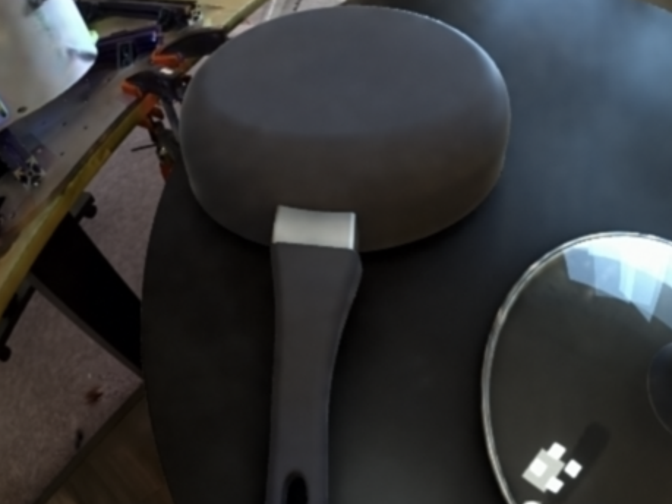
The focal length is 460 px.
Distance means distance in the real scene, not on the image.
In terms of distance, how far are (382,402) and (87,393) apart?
42.87 inches

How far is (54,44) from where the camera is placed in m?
0.40

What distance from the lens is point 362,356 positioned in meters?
0.27

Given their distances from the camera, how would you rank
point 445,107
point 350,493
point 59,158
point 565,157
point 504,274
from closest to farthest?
point 350,493
point 445,107
point 504,274
point 565,157
point 59,158

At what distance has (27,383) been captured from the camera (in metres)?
1.08

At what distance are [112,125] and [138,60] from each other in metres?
0.12

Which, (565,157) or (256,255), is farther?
(565,157)

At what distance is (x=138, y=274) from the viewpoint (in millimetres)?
1249

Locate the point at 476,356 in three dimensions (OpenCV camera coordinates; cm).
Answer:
(8.5, 6.3, 26.4)

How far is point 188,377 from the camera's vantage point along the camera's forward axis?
27.1 centimetres

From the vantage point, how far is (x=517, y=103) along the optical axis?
0.41m

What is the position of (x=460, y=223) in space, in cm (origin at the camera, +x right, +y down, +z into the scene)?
(8.9, -2.2, 32.4)

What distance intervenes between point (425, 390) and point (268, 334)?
4.05 inches

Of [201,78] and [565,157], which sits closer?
[201,78]

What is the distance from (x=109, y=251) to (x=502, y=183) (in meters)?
1.28

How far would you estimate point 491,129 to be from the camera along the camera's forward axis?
0.926 feet

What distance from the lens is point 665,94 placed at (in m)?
0.43
